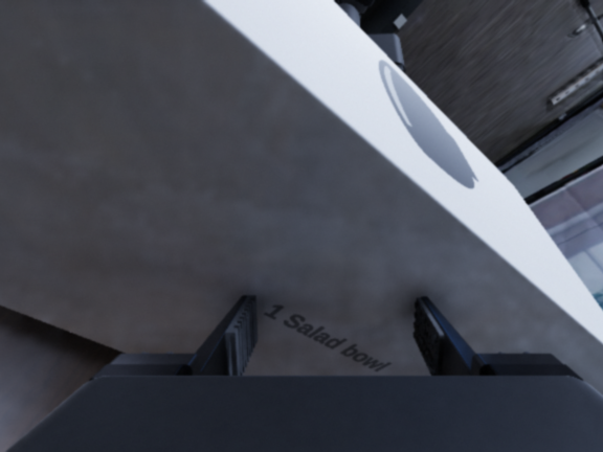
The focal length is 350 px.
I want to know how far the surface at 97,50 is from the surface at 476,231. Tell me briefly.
15.1 centimeters

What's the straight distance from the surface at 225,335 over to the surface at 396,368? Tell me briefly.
I get 12.2 centimeters.

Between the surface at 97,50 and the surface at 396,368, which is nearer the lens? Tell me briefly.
The surface at 97,50 is nearer.

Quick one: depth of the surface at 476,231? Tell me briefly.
That's 14.3 centimeters.

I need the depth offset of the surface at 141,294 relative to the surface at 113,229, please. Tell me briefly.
About 2.7 centimeters.

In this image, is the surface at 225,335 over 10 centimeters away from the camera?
Yes

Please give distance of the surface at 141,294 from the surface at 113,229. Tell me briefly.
It's about 4.3 centimeters.

